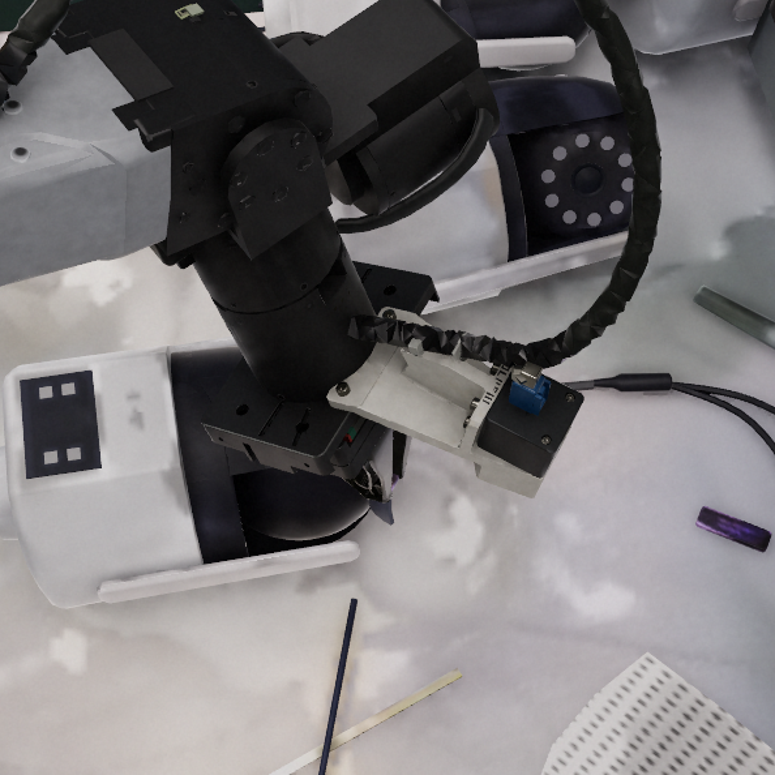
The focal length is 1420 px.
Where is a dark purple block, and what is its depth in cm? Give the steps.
Pixel: (750, 538)
Endpoints: (698, 515), (768, 542)
Apparent size = sqrt((768 - 698)^2 + (542 - 515)^2) = 75 px
Real size: about 3.9 cm
Distance from the camera = focal length * real size / apparent size = 1420 * 3.9 / 75 = 73.8 cm
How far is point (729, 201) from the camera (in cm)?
88.5
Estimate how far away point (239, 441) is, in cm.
58.6
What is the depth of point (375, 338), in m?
0.558
